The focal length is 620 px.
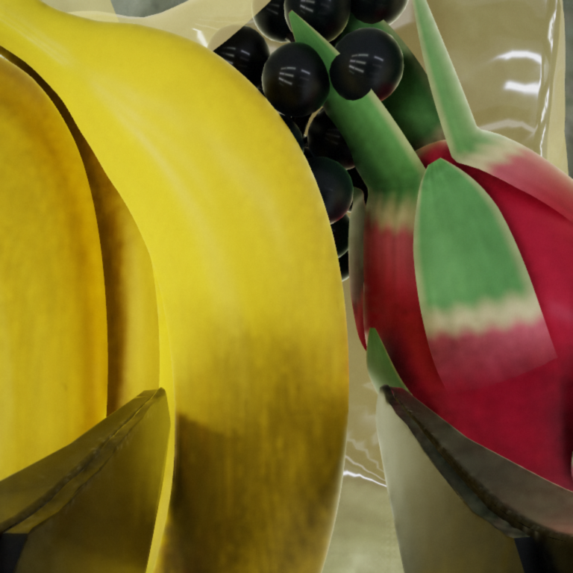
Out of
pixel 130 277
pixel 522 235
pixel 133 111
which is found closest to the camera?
pixel 133 111

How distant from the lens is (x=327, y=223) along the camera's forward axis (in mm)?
119

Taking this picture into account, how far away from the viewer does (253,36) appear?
0.177m

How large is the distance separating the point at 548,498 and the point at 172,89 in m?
0.084

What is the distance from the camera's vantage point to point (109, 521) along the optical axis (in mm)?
102

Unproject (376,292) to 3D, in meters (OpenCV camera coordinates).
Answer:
(0.025, 0.002, 0.173)

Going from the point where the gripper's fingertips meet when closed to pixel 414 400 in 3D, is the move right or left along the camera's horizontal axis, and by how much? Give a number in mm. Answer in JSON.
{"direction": "right", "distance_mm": 30}

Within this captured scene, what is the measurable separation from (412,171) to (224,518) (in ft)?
0.315

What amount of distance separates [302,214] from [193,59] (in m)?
0.033

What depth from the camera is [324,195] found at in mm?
163

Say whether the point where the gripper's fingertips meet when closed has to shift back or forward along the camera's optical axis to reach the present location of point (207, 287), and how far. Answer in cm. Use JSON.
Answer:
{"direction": "back", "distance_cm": 2.9}

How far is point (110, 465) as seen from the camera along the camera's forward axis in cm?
10.2

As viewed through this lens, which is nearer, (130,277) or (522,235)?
(522,235)

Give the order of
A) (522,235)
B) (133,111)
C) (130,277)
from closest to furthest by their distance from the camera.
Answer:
(133,111)
(522,235)
(130,277)

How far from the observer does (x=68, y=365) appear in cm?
16.6

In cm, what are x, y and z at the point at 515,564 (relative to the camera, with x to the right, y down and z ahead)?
(2.4, 3.0, 6.6)

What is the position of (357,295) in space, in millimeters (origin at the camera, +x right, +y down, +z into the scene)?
(23, 3, 201)

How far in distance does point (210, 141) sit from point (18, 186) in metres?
0.062

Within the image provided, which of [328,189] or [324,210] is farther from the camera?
[328,189]

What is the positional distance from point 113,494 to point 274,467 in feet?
0.099

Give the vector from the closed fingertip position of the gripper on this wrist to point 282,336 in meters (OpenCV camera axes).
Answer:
(0.003, -0.012, -0.028)

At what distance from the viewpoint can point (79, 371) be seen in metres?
0.168

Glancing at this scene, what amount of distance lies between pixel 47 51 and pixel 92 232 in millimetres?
63

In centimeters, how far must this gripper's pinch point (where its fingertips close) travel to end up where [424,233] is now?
5.2

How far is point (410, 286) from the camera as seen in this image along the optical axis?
0.526ft

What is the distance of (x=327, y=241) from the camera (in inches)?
4.62

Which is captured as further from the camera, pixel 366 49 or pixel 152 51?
pixel 366 49
